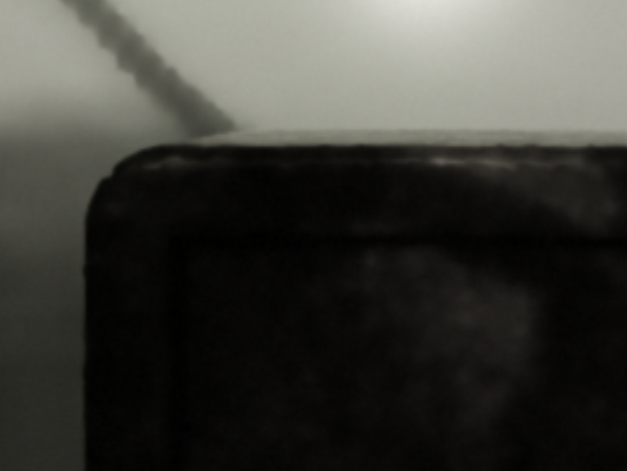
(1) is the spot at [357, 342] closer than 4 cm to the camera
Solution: No
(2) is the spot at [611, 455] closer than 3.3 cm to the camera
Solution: No
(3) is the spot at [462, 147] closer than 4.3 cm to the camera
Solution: No
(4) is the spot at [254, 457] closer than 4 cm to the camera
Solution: No
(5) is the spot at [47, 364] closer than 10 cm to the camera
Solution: No
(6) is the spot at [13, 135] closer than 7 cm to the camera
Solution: No
